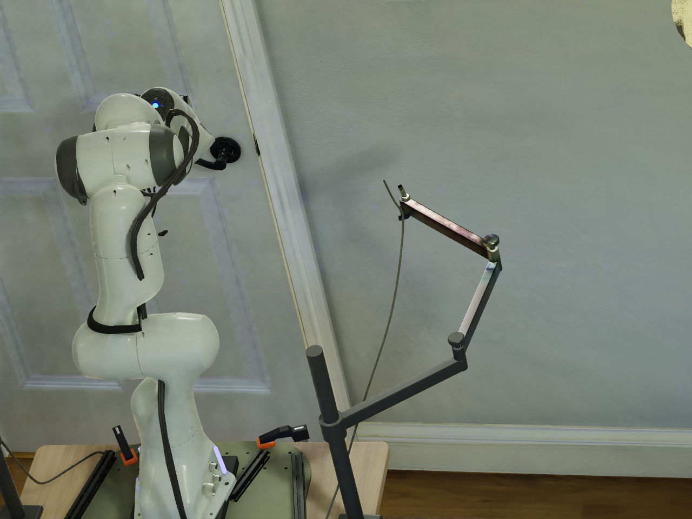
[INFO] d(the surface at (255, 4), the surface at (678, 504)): 1.45 m
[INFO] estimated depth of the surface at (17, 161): 5.26 m
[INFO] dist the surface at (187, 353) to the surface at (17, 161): 1.13 m
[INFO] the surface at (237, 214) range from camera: 5.23 m
